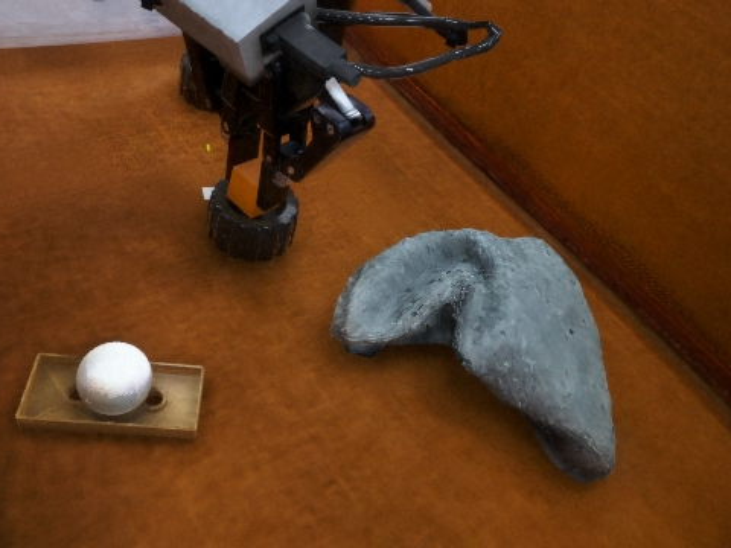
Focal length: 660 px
Give the depth of the small orange block at (242, 177) relative to the camera. roughly 413 mm
What's farther from the viewpoint: pixel (663, 471) or pixel (55, 420)? pixel (663, 471)
what depth is pixel (530, 268) at roughly 391 mm
From this vantage point, how far off is pixel (276, 519)? roughly 324 mm
What is the distance between the camera and pixel (183, 175)? roughly 475 mm
